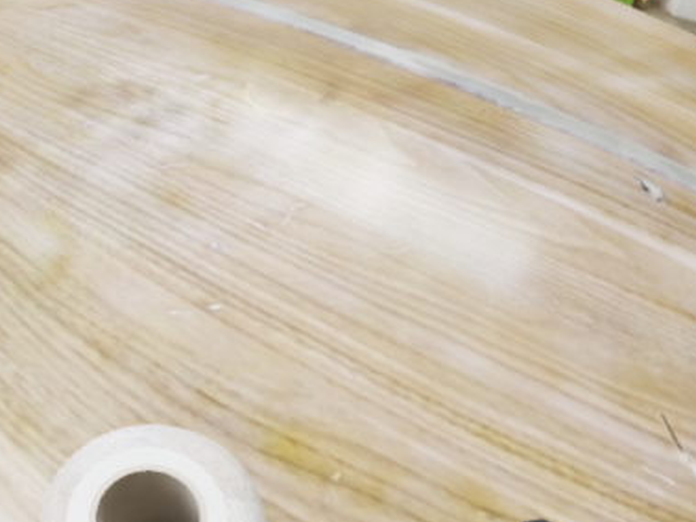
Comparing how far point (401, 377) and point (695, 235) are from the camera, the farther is point (695, 235).
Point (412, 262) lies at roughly 11.8 inches from the camera.
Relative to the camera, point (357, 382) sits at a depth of 10.0 inches.
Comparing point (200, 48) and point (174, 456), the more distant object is point (200, 48).
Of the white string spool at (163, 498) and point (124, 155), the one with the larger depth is point (124, 155).
